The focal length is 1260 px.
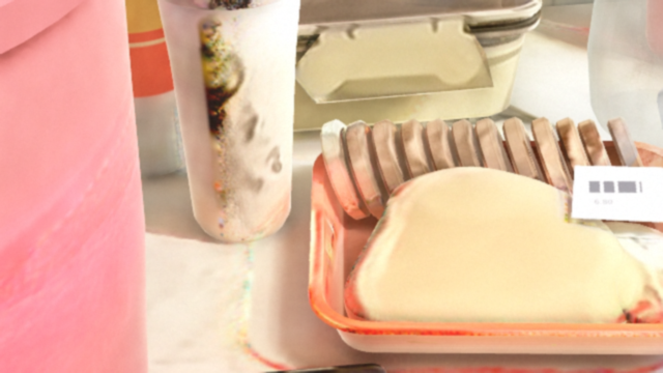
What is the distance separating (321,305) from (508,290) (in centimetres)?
9.6

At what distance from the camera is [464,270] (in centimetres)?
65.1

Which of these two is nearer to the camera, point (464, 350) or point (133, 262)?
point (133, 262)

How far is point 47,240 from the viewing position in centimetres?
42.5

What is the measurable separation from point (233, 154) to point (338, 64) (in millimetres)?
112

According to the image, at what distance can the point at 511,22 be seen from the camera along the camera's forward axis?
79.7cm

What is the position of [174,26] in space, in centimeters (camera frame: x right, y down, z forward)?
(-8.2, -8.4, 65.8)

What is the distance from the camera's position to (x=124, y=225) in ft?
1.57

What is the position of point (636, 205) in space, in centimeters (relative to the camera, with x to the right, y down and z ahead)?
(16.5, 1.0, 67.8)

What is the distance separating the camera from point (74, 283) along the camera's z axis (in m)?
0.45

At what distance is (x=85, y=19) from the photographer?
41.4 centimetres

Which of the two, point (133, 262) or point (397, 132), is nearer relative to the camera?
point (133, 262)

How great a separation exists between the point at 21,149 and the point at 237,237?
34.0 centimetres

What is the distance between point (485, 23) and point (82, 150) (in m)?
0.42

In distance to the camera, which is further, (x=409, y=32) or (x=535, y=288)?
(x=409, y=32)

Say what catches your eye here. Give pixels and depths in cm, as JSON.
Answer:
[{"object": "packaged food", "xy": [432, 200], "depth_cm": 68.7}, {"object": "tall white container", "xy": [243, 86], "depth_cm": 67.0}]

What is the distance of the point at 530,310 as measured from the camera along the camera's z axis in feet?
2.09

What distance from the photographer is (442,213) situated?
0.68m
